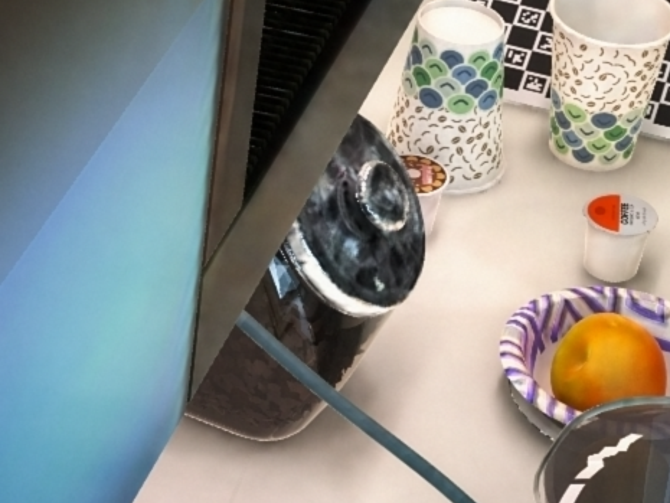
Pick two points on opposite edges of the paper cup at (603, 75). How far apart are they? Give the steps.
Real size: about 7.3 cm
Edge pixels: (552, 75), (658, 75)
Apparent size = 658 - 552 = 106 px
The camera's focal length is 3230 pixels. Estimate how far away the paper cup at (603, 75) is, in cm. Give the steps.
Distance = focal length * real size / apparent size = 3230 * 7.3 / 106 = 222.4 cm
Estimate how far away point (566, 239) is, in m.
2.176
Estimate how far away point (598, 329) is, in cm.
197.5
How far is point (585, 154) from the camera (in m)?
2.242
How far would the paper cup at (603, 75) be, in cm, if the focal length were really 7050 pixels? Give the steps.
Distance = focal length * real size / apparent size = 7050 * 7.3 / 106 = 485.5 cm
